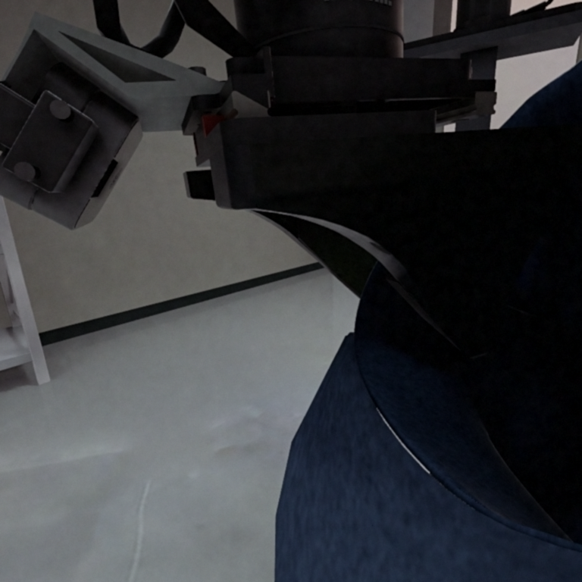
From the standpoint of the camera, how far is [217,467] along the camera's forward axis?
3.490ft

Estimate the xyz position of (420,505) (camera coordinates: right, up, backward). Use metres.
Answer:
(0.037, -0.062, -0.100)

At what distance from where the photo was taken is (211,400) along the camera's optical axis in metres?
1.415

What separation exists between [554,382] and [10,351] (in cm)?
200.6

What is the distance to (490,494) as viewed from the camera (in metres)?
0.110

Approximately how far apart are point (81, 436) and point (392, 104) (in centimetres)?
147.2

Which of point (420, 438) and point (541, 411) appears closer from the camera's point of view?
point (420, 438)

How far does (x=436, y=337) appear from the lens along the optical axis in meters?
0.163

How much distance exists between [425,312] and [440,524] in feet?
0.208

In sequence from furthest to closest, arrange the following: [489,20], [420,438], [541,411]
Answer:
[489,20]
[541,411]
[420,438]

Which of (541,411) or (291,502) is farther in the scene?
(541,411)

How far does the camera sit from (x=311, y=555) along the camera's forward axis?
0.105 meters

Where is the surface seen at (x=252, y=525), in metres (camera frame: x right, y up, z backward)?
(-0.096, -0.589, -0.870)

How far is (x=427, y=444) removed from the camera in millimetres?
119

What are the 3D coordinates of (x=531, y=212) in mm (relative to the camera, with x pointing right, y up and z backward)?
(72, 23, -103)

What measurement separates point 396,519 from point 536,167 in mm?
106

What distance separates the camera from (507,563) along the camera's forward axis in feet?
0.262

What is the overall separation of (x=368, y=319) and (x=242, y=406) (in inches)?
51.55

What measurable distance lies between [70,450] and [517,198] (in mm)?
1452

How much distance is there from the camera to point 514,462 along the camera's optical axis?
158mm

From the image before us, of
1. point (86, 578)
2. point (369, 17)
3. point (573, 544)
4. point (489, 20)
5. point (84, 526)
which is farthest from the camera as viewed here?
point (84, 526)

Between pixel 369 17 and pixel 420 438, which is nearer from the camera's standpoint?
pixel 369 17

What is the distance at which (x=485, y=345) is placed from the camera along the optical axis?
0.446 feet
